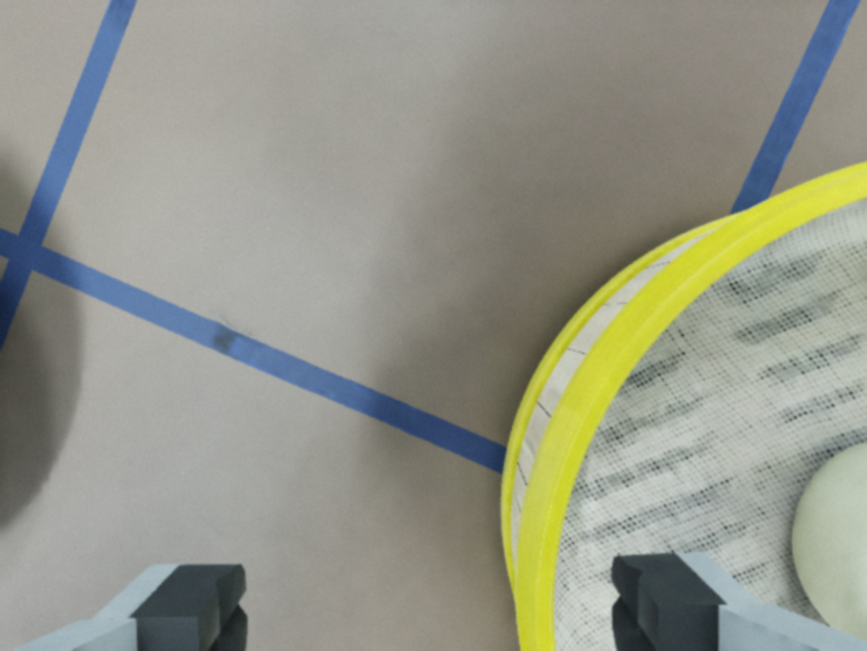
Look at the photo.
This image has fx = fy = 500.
Query: Pixel (705,202): still ahead of the fingertips after they advance 150 millimetres in the direction they face? Reply YES or NO.
Result: NO.
Query: Does the robot need to move its hand up or down, as its camera sees things, to point at pixel (705,202)?
Result: Up.
Query: Estimate the camera's range to pixel (249,34). Use mm.
Result: 186 millimetres.
Query: Pixel (705,202), relative to the gripper: left side or right side?
Result: Right.
Query: The gripper should point straight at pixel (249,34). How far must it move in each in-plane direction in mm?
Result: Left by 67 millimetres, up by 151 millimetres.
Query: Do the fingers need to come up or go down in the wrist cam's view to aim at pixel (415,12)?
Result: Up.
